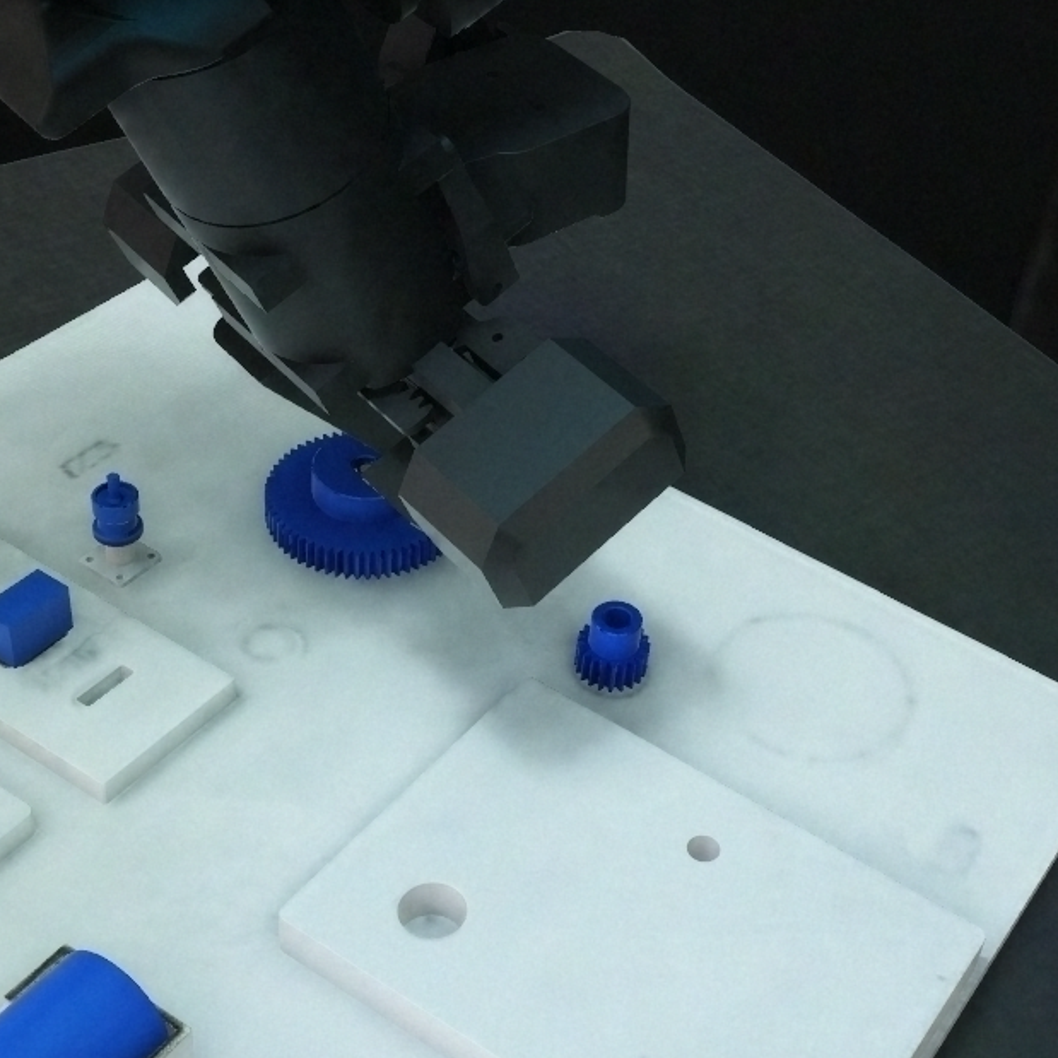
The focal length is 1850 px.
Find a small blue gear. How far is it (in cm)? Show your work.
Location: (621, 633)
Opposite edges: (606, 688), (620, 601)
Span in pixels = √((620 - 606)² + (688 - 601)²) = 88 px
True span ≈ 2.6 cm
Distance from the camera = focal length × true span / span in pixels = 1850 × 2.6 / 88 = 54.7 cm
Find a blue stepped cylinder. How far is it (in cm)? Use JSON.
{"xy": [115, 503], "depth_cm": 54.5}
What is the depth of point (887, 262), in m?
0.77
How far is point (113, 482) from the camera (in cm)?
54.1
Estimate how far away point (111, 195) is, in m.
0.52
